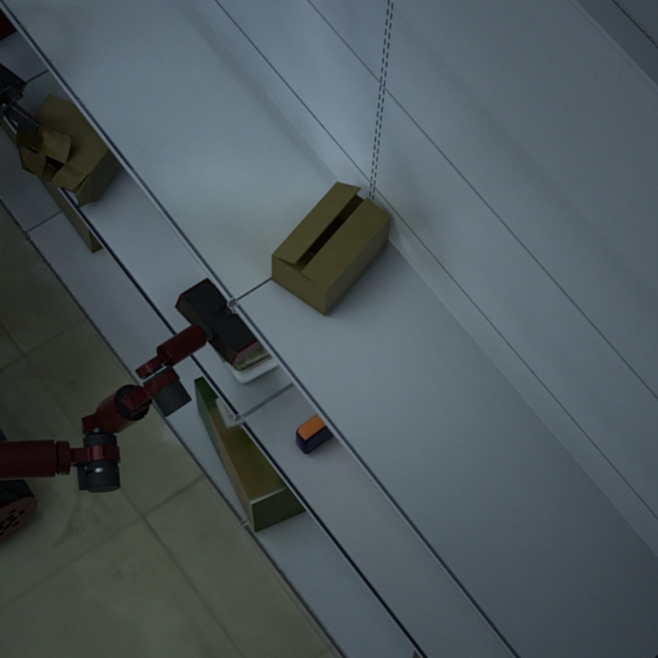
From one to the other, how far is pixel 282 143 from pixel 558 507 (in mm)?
829

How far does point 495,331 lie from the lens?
10.355 ft

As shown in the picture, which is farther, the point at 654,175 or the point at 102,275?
the point at 102,275

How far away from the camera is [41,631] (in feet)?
13.914

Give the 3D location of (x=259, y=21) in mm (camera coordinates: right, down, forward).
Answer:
(-120, -531, 3300)

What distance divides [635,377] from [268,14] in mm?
933

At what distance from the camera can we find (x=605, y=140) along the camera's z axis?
247.3cm

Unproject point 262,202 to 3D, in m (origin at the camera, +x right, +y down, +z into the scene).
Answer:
(-0.117, -0.223, 3.367)

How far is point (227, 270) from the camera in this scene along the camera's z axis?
330.4 cm

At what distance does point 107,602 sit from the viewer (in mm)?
4275

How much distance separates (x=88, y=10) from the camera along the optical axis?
3539mm

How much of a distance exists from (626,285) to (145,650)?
1.936 meters

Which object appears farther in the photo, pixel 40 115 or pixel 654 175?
pixel 40 115

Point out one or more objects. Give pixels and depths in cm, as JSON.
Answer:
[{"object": "cardboard box", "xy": [355, 221], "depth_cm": 323.8}]

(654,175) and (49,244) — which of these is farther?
(49,244)

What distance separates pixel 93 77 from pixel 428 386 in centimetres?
85.2

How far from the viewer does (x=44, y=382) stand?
4.512 m

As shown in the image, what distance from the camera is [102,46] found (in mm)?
3505
